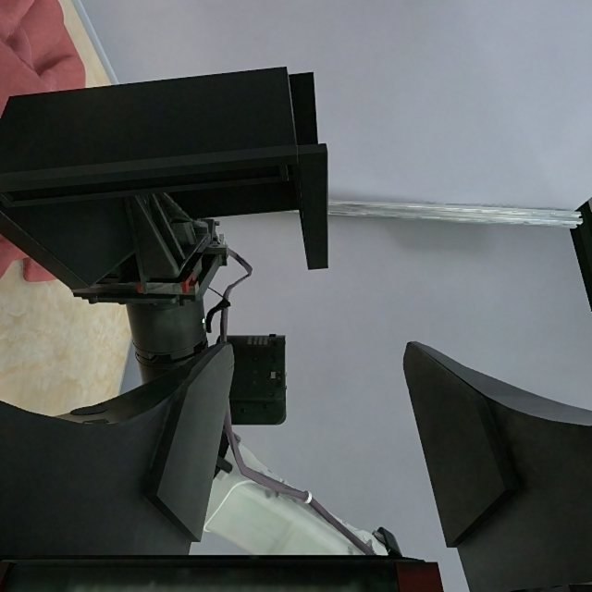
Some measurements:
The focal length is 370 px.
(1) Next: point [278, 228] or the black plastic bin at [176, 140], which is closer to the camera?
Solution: black plastic bin at [176, 140]
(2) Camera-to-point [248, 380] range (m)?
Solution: 0.29
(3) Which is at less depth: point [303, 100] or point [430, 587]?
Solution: point [430, 587]
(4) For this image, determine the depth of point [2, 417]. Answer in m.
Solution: 0.04
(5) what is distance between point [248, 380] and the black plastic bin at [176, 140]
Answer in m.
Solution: 0.21
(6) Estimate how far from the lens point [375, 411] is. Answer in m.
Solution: 0.74
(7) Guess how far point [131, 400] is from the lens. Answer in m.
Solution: 0.08
